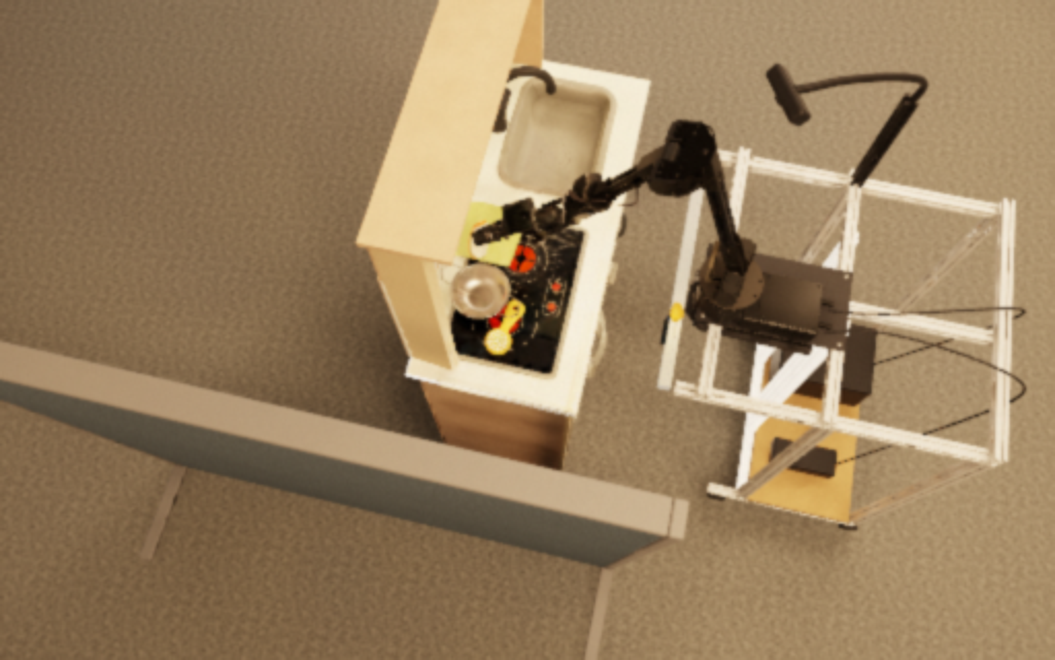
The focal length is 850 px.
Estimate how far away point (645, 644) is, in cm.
184.6
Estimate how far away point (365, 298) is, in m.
2.15
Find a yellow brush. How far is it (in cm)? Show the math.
Position in the image: (497, 341)
Endpoints: (493, 354), (514, 301)
Size in the image = sqrt((514 - 493)^2 + (354 - 301)^2) = 57 px
True size: about 9.7 cm
Depth = focal length * true size / size in the image = 850 * 9.7 / 57 = 144.6 cm
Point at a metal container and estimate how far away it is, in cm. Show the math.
Position in the image: (483, 289)
Endpoints: (449, 290), (510, 290)
Size in the image = 510 - 449 = 61 px
True size: about 10.0 cm
Depth = focal length * true size / size in the image = 850 * 10.0 / 61 = 139.3 cm
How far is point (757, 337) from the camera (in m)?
1.36
